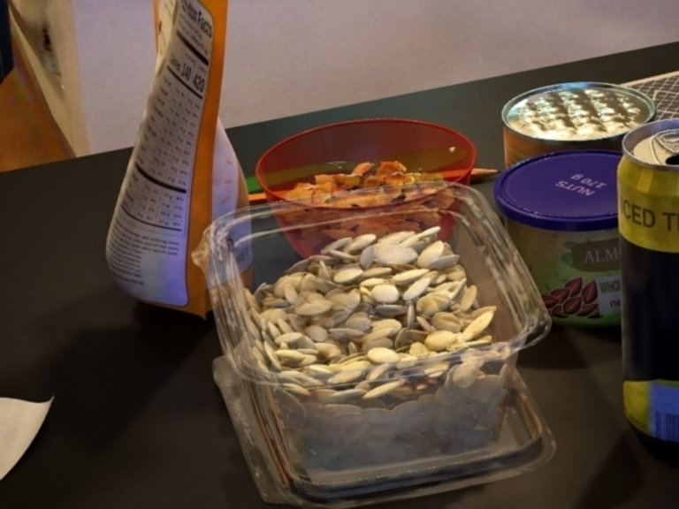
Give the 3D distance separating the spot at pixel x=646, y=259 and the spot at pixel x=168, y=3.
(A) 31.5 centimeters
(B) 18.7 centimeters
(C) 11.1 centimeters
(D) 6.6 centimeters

A

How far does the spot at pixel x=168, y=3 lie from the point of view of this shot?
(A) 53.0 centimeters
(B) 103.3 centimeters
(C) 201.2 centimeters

B

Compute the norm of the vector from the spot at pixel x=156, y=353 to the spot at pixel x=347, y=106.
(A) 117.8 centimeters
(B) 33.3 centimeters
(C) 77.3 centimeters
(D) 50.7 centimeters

B

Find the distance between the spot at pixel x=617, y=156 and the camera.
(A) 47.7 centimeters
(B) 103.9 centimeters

B

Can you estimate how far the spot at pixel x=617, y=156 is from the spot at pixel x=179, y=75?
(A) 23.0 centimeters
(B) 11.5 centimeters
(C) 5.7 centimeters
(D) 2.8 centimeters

A

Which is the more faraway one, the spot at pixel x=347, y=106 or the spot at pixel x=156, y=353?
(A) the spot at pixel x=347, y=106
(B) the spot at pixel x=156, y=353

A

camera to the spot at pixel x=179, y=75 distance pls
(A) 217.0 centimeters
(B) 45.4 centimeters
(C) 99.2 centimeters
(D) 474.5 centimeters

C

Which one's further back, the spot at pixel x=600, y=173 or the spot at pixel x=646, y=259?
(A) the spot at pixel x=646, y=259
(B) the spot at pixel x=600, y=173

B

